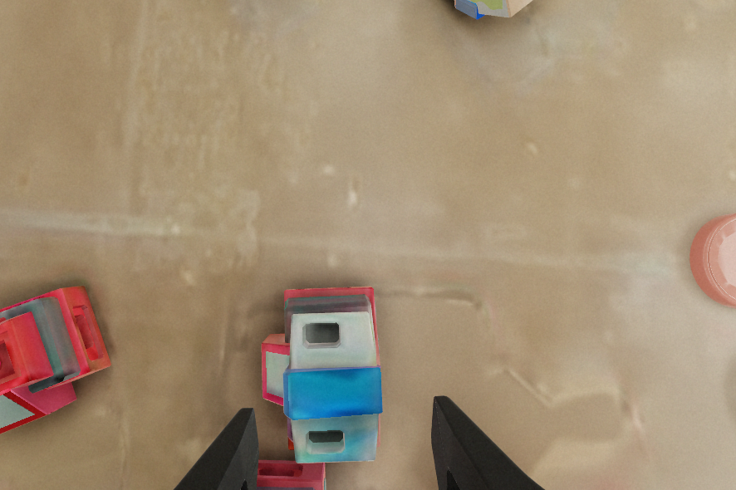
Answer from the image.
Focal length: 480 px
Operator: Looking down the gripper's axis, how far ahead of the tips is the spot at pixel 287,470 (inches)?
Robot: The spot at pixel 287,470: 1.1 inches.
Operator: Looking down the gripper's axis, how far ahead of the tips is the spot at pixel 234,2 (inches)?
Robot: The spot at pixel 234,2: 4.4 inches.
Operator: Looking down the gripper's axis, how far ahead of the tips is the spot at pixel 389,197 (inches)?
Robot: The spot at pixel 389,197: 3.0 inches.
Operator: Q: lateral offset of the spot at pixel 287,470 from the end effector's fingertips. (in inches)
Robot: Approximately 0.6 inches to the left.
